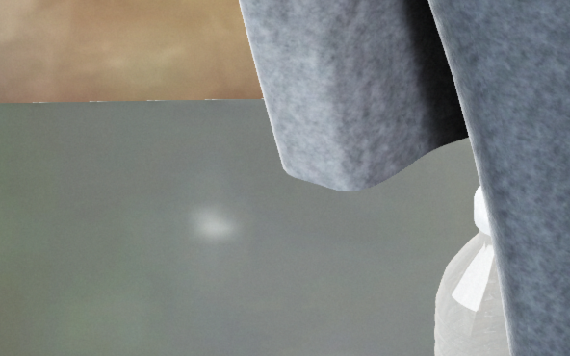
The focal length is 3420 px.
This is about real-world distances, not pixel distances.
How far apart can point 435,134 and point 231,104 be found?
0.84 m

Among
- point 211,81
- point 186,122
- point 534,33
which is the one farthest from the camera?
point 211,81

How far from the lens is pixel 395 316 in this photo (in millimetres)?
1712

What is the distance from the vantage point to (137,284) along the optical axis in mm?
1744

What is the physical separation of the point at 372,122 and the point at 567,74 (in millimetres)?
73

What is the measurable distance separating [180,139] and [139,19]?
0.521 ft

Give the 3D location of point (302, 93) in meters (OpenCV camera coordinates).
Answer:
(0.005, -0.025, 1.026)

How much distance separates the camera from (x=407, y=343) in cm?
169.2

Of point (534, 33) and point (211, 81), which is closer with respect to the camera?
point (534, 33)

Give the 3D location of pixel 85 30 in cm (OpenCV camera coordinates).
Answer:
(-11.7, -8.7, 200.3)

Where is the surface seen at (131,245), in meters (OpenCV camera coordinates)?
(-0.080, 0.035, 1.773)

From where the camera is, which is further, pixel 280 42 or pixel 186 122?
pixel 186 122

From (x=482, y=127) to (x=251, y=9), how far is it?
7.7 centimetres

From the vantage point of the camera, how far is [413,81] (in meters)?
1.04

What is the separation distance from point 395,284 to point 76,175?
0.20 metres

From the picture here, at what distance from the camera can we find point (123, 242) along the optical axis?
1776mm

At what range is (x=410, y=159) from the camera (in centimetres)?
104.5

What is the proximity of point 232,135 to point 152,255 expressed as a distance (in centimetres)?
12.1

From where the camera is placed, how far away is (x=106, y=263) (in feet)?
5.78

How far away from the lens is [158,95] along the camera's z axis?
2.02m

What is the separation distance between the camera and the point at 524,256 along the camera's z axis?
102.6 centimetres

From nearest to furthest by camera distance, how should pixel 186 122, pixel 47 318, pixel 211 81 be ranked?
pixel 47 318, pixel 186 122, pixel 211 81
